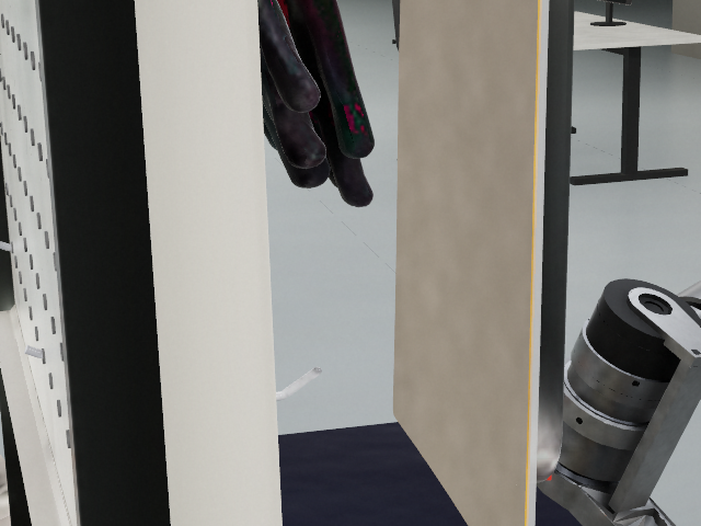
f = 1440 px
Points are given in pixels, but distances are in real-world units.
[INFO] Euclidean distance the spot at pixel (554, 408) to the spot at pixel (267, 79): 8.1 inches
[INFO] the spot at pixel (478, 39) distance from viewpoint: 13.4 inches
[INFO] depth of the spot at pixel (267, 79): 19.5 inches
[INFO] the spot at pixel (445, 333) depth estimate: 14.7 inches
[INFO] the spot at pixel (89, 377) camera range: 5.8 inches
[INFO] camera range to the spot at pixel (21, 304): 26.3 inches
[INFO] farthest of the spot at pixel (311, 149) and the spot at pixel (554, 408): The spot at pixel (311, 149)
